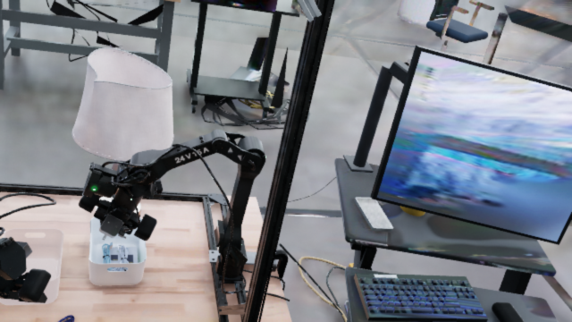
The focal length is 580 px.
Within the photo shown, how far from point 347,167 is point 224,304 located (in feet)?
2.256

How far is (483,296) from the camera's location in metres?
1.621

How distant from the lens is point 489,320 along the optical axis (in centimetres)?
153.7

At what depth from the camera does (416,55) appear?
142.8cm

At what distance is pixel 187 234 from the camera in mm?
1688

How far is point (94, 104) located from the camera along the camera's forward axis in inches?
55.91

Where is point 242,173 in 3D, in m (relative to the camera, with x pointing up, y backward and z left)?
(-0.030, -1.353, 0.101)

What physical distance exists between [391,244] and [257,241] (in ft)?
1.299

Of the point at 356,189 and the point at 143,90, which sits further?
the point at 356,189

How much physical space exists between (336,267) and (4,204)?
5.872 ft

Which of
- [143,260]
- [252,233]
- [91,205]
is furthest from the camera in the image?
[252,233]

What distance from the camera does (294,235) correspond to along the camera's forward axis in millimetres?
3220

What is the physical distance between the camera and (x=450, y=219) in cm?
176.9

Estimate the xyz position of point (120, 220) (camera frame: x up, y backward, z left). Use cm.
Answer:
(-14.0, -136.8, 39.0)

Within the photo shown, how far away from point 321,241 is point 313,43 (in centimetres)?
245.6

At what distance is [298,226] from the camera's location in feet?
10.828
